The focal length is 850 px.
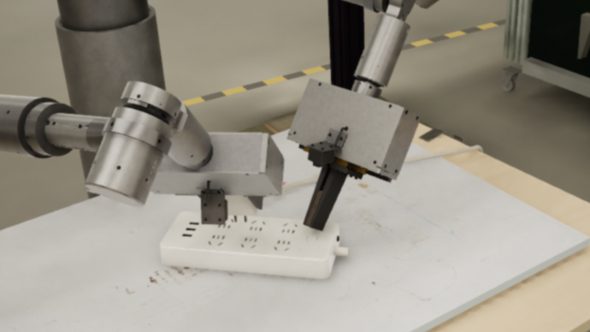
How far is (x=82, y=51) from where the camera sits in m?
1.275

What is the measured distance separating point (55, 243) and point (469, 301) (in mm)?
540

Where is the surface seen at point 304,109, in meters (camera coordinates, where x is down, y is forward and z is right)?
(-0.071, 1.070, 0.012)

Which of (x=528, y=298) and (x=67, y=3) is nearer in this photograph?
(x=528, y=298)

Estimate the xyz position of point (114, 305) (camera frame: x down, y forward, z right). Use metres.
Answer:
(0.164, 0.995, -0.213)

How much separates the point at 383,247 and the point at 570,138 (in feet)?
6.023

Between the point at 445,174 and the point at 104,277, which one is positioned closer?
the point at 104,277

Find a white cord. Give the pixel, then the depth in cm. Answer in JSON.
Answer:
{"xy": [439, 154], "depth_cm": 127.4}

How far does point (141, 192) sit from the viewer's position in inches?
27.80

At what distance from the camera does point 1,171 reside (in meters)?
2.725

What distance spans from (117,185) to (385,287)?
1.367 ft

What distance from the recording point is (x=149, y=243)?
3.635 ft

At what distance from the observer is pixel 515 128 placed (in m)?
2.806

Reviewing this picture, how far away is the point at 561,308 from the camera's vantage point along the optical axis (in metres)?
0.978

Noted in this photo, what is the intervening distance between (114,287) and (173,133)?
335mm

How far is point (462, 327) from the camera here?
0.957 m

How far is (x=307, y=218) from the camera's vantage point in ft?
3.419

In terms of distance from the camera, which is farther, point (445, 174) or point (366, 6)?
point (445, 174)
